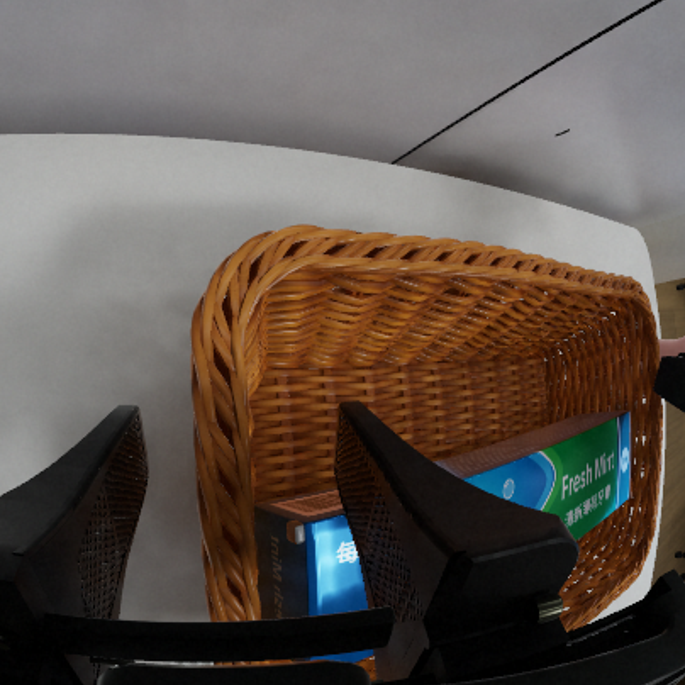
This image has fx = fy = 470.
Out of the spot at pixel x=584, y=167 and the spot at pixel x=606, y=195, which is closer in?
Going with the spot at pixel x=584, y=167.
Checking: how far is the spot at pixel x=302, y=5 from my camera right now?
Close to 138 mm.
Could you check which is nearer to the camera, the spot at pixel x=601, y=211 or the spot at pixel x=19, y=204?
The spot at pixel x=19, y=204 is closest.
